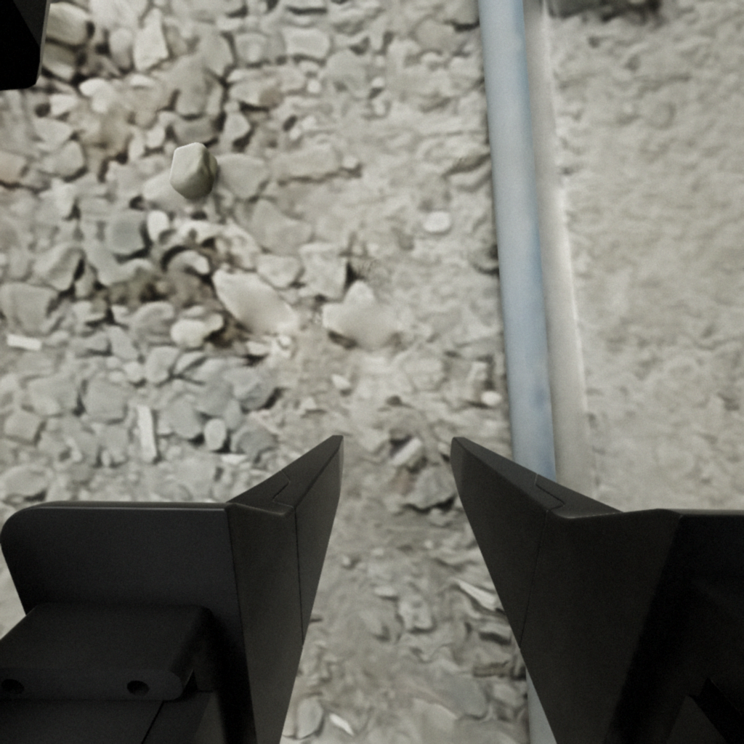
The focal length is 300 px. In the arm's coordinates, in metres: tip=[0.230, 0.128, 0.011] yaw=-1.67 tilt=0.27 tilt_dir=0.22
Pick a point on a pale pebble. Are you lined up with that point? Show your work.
Pale pebble: pixel (185, 174)
Where the gripper would land: (397, 423)
Gap right in the image ≈ -0.116 m
Gap up in the image ≈ 0.135 m
Image right, in the arm's axes = (cos(yaw), sin(yaw)) = (cos(-1.67), sin(-1.67)) = (-0.099, -0.995)
Image up, in the arm's axes = (-sin(yaw), cos(yaw)) = (0.995, -0.099)
Move = gap right * image right + gap up * image up = -0.116 * (-0.099, -0.995) + 0.135 * (0.995, -0.099) = (0.146, 0.102) m
Target = tip + move = (0.230, 0.128) + (0.146, 0.102) = (0.376, 0.230) m
Distance to move = sqrt(0.146^2 + 0.102^2) = 0.178 m
Lined up (within 0.02 m)? 0.178 >= 0.02, so no
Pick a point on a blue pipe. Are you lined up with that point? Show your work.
Blue pipe: pixel (495, 27)
Where the gripper would land: (397, 423)
Gap right in the image ≈ 0.043 m
Gap up in the image ≈ 0.189 m
Image right, in the arm's axes = (cos(yaw), sin(yaw)) = (cos(-1.67), sin(-1.67)) = (-0.099, -0.995)
Image up, in the arm's axes = (-sin(yaw), cos(yaw)) = (0.995, -0.099)
Move = gap right * image right + gap up * image up = 0.043 * (-0.099, -0.995) + 0.189 * (0.995, -0.099) = (0.184, -0.061) m
Target = tip + move = (0.230, 0.128) + (0.184, -0.061) = (0.414, 0.067) m
Distance to move = sqrt(0.184^2 + (-0.061)^2) = 0.194 m
Lined up (within 0.02 m)? 0.194 >= 0.02, so no
